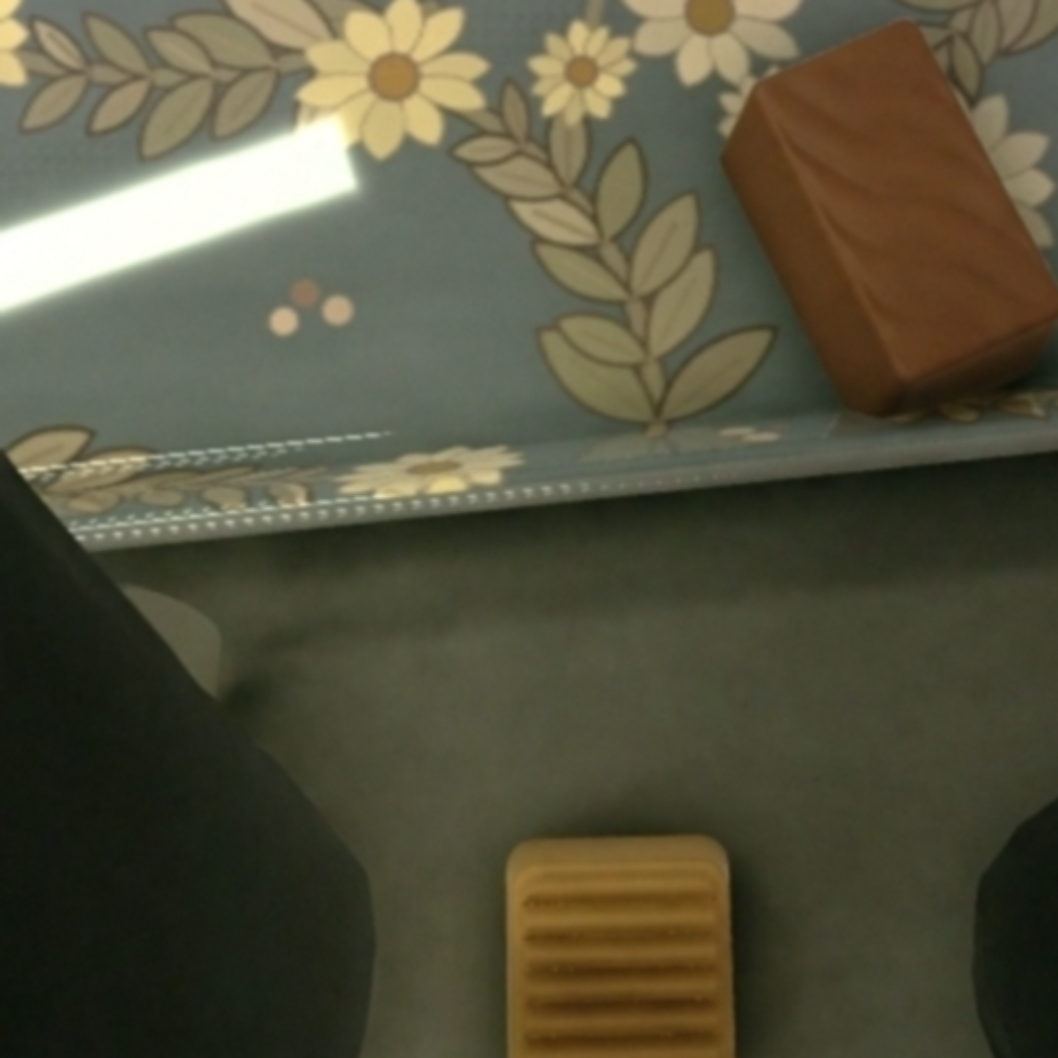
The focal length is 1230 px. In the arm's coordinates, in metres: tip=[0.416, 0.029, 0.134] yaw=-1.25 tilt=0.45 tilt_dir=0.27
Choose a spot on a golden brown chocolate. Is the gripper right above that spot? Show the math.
Golden brown chocolate: at (577, 966)
Where the gripper would land: (654, 830)
Gap right in the picture ≈ -0.008 m
Gap up in the picture ≈ -0.012 m
Picture right, in the arm's axes = (cos(yaw), sin(yaw)) = (cos(-1.25), sin(-1.25)) = (0.315, -0.949)
Picture up, in the arm's axes = (-sin(yaw), cos(yaw)) = (0.949, 0.315)
Move = gap right × picture right + gap up × picture up = -0.008 × (0.315, -0.949) + (-0.012) × (0.949, 0.315) = (-0.014, 0.004) m
New position = tip + move = (0.416, 0.029) + (-0.014, 0.004) = (0.402, 0.033) m
Length of the move = √((-0.014)² + 0.004²) = 0.015 m
Lined up (within 0.02 m)? 0.015 < 0.02, so yes
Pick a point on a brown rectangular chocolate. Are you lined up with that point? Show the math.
Brown rectangular chocolate: at (891, 135)
Where the gripper would land: (654, 830)
Gap right in the picture ≈ 0.022 m
Gap up in the picture ≈ 0.066 m
Picture right, in the arm's axes = (cos(yaw), sin(yaw)) = (cos(-1.25), sin(-1.25)) = (0.315, -0.949)
Picture up, in the arm's axes = (-sin(yaw), cos(yaw)) = (0.949, 0.315)
Move = gap right × picture right + gap up × picture up = 0.022 × (0.315, -0.949) + 0.066 × (0.949, 0.315) = (0.070, 0.000) m
New position = tip + move = (0.416, 0.029) + (0.070, 0.000) = (0.486, 0.029) m
Length of the move = √(0.070² + 0.000²) = 0.070 m
Lined up (within 0.02 m)? 0.070 ≥ 0.02, so no
